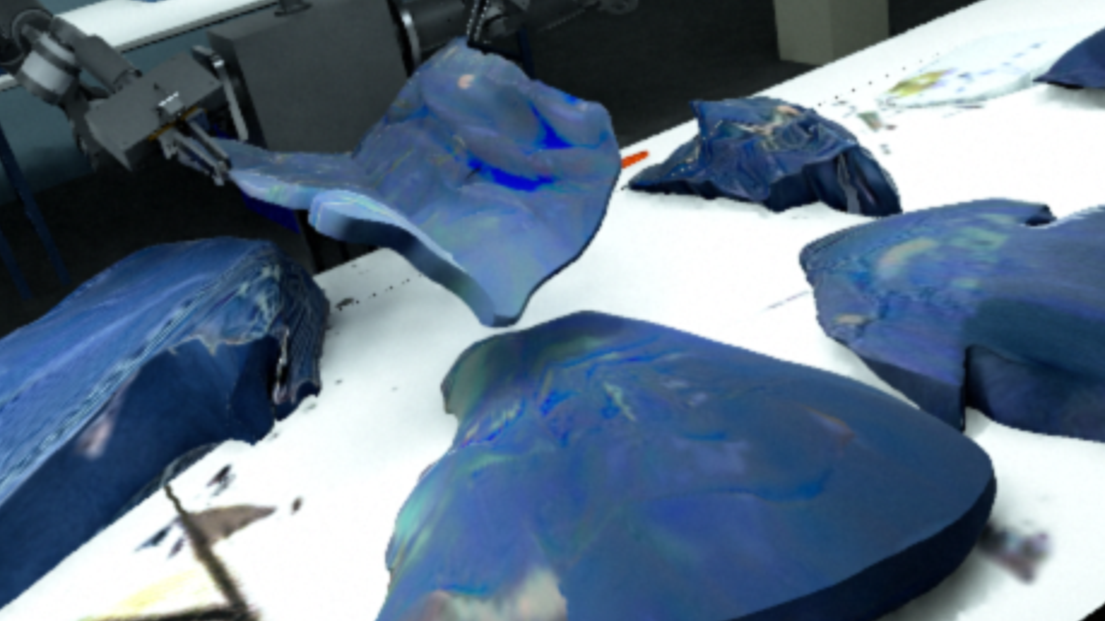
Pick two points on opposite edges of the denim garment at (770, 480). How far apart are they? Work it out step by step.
Real size ≈ 58.7 cm
Edge pixels: (387, 543), (979, 446)
Apparent size = √((979 − 387)² + (543 − 446)²) = 600 px
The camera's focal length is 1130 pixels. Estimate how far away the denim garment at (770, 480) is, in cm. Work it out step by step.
Depth = focal length × real size ÷ apparent size = 1130 × 58.7 ÷ 600 = 110.6 cm
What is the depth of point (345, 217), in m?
1.19
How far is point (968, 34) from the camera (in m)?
2.26
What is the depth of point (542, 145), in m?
1.52
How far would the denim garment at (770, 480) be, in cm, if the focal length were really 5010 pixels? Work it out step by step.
Depth = focal length × real size ÷ apparent size = 5010 × 58.7 ÷ 600 = 490.1 cm
